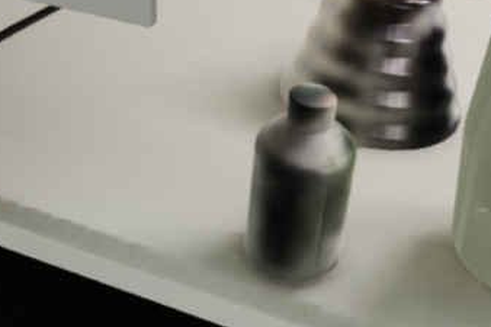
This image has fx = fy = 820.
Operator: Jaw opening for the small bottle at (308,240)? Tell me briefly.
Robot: 5.9 cm, roughly.
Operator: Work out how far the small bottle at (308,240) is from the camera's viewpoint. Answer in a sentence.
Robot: It's 47.2 cm away.
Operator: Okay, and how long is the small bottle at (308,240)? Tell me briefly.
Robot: close to 11.9 cm
